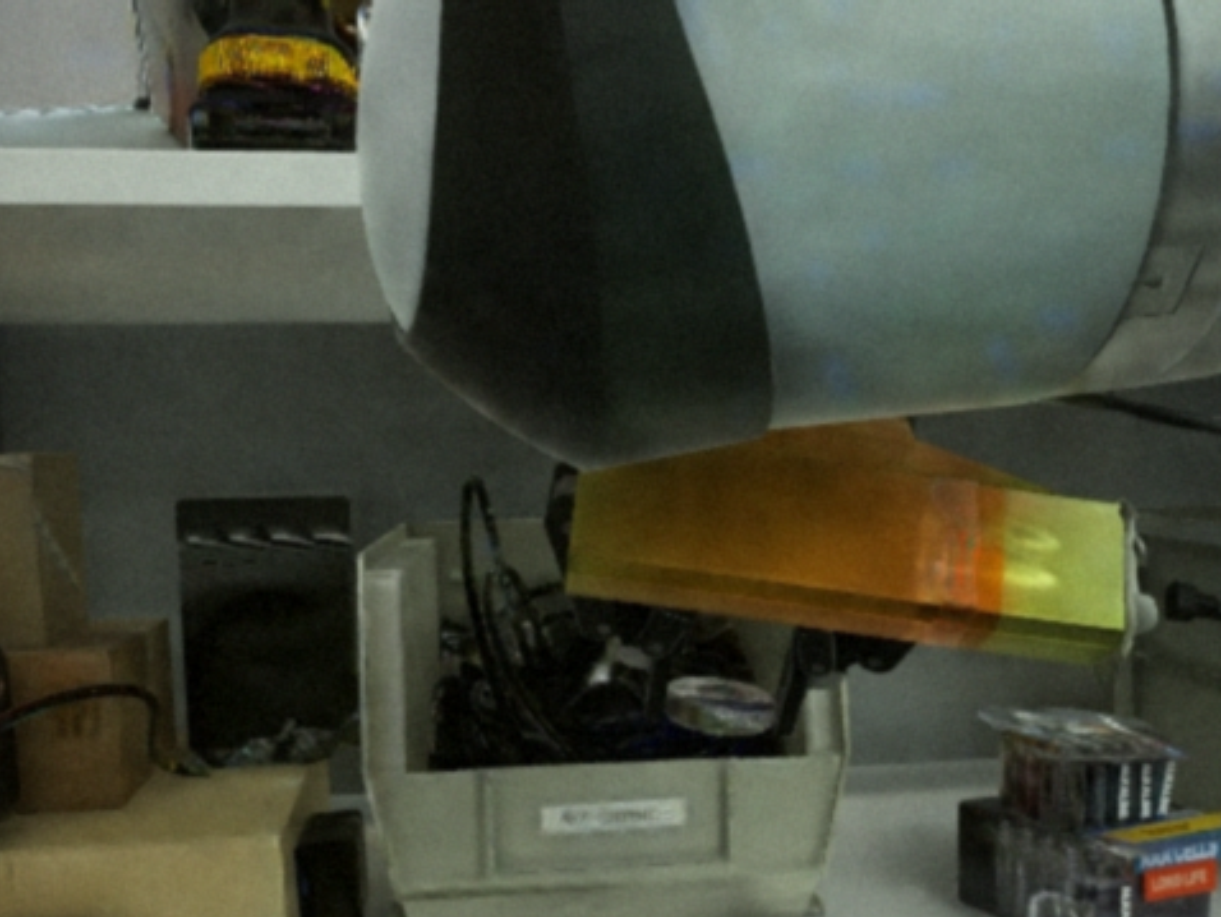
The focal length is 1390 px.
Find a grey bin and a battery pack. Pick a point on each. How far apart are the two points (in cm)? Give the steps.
Grey bin: pixel (609, 874), depth: about 59.0 cm
Battery pack: pixel (1089, 795), depth: about 61.0 cm
Offset in the image plane: about 21.2 cm
Depth offset = 61.0 - 59.0 = 2.0 cm
Straight-line distance = sqrt(offset in the image plane^2 + depth offset^2) = sqrt(21.2^2 + 2.0^2) = 21.3 cm
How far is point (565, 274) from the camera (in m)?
0.19
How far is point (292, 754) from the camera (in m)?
0.72
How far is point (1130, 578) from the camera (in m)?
0.34
